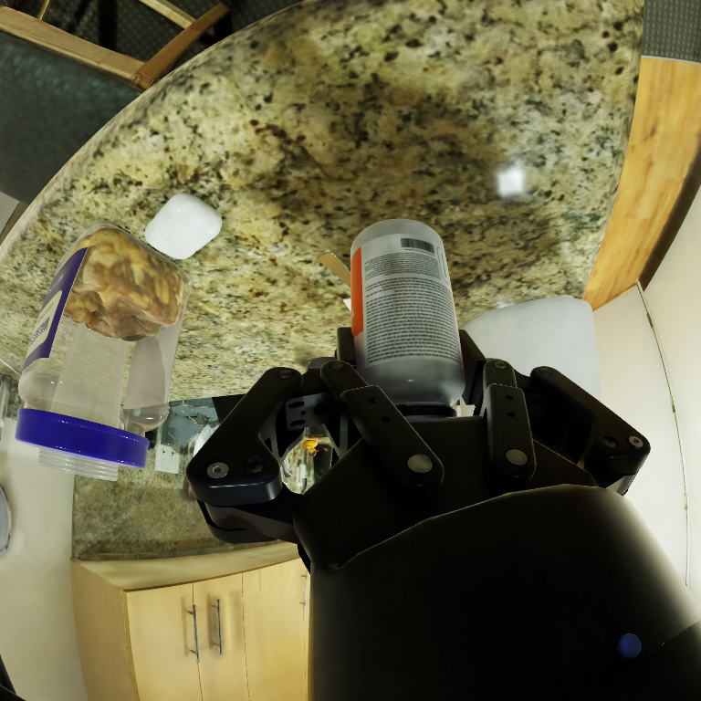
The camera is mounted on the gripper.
In this picture, how far from the camera is the bottle near [414, 287]? Tell me briefly.
145 millimetres or so.
So is the clear jar near [118, 311] further from the camera than 130 millimetres, would you say? Reply YES or NO.
YES
Estimate the camera's range to point [553, 110]. Tell me briefly.
Looks like 145 millimetres.
Along the viewing direction, how far away is point [532, 337]? Answer in a sentence.
Point [532, 337] sits about 327 millimetres away.
If you stretched a string from the bottle near [414, 287] straight to the clear jar near [118, 311], how long would it be? Answer in a sentence.
The distance is about 207 millimetres.
